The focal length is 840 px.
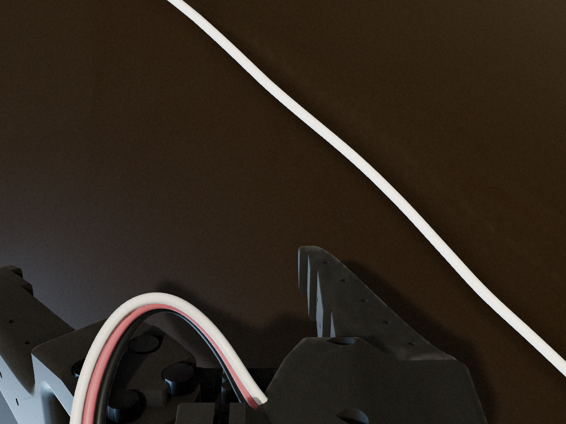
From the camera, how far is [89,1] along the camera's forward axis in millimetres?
297

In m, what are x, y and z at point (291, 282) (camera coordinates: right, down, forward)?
(0.003, 0.024, 0.292)

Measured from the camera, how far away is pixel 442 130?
25.4 cm

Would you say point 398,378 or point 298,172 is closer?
point 398,378

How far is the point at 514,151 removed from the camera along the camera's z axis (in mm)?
247

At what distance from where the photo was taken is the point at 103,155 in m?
0.313

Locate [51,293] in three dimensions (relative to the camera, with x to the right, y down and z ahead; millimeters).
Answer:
(-95, 33, 343)

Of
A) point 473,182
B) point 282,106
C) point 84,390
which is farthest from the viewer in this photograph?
point 282,106

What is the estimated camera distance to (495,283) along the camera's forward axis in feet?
0.852

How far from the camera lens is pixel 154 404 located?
4.93 inches

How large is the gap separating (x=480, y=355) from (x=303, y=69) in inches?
4.20

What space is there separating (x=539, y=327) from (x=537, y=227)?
0.103ft

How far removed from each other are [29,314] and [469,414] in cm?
9.0

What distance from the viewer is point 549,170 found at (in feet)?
0.799

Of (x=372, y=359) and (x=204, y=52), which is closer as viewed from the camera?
(x=372, y=359)

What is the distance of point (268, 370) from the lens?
0.458 feet

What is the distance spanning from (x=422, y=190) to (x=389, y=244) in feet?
0.072

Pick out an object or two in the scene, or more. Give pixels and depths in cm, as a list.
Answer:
- white cable [448, 253]: 24.8 cm
